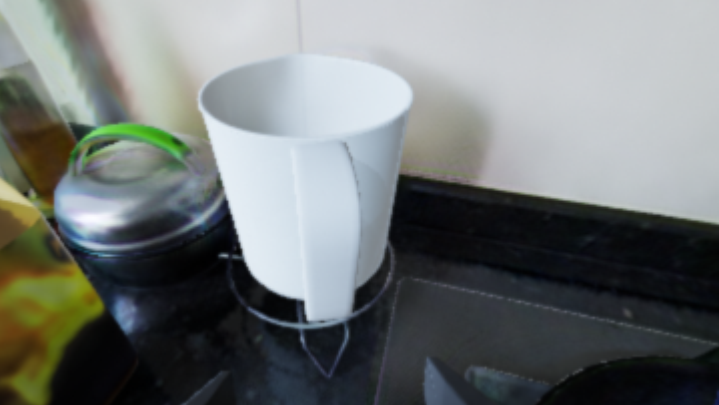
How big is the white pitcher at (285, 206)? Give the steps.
Actual size ~ 17.1 cm
Endpoints: (270, 290), (313, 54)
Size in the image = sqrt((313 - 270)**2 + (290 - 54)**2) = 240 px
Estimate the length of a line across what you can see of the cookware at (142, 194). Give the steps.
Actual size ~ 9.7 cm
Endpoints: (142, 124), (142, 254)
Size in the image = 254 - 124 = 130 px
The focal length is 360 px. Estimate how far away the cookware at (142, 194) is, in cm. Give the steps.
Depth = focal length * actual size / size in the image = 360 * 9.7 / 130 = 26.9 cm
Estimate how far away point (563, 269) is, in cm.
33.0
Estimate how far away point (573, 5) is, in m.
0.24
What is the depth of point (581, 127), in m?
0.28
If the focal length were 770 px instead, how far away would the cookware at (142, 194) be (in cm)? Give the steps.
Depth = focal length * actual size / size in the image = 770 * 9.7 / 130 = 57.5 cm
